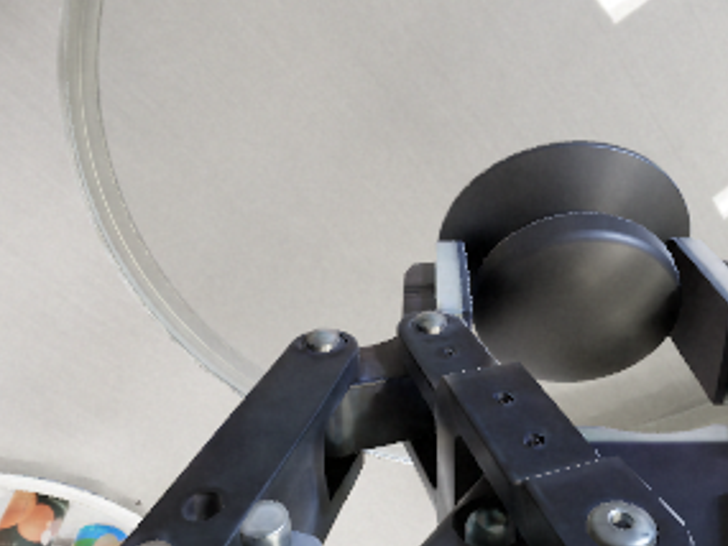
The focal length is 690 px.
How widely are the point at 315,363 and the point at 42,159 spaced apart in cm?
28.2

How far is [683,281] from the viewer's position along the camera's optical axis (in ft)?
0.476

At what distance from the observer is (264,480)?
8.7 cm

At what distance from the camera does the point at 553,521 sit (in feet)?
0.224

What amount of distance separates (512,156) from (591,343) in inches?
1.71

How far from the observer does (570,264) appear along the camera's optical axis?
0.135m

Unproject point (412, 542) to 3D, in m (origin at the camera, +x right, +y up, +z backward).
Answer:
(0.040, -0.217, -0.558)

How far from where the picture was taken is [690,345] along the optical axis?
14.1cm

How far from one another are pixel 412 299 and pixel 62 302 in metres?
0.320

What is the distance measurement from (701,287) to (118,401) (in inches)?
15.94

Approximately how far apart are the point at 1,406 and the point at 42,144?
0.719ft

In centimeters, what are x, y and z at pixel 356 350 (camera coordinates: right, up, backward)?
(-0.1, -1.3, -11.4)

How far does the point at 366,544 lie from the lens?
565 mm

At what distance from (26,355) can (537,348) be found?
37.9cm

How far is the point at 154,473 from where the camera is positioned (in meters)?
0.514

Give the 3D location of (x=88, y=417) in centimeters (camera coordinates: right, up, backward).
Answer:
(-18.1, -9.6, -47.5)

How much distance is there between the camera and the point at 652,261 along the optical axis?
0.444 ft

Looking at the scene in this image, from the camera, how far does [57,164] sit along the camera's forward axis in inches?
13.53
